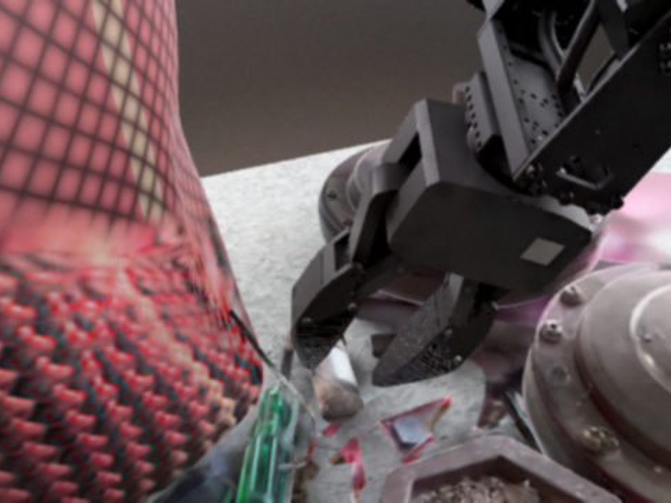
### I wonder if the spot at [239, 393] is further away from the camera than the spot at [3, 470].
Yes.

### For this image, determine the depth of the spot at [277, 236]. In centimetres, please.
About 61.9cm.

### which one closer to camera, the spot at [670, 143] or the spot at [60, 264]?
The spot at [60, 264].

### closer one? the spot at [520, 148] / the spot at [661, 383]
The spot at [520, 148].

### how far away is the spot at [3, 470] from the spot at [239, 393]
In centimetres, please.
About 10.9cm.

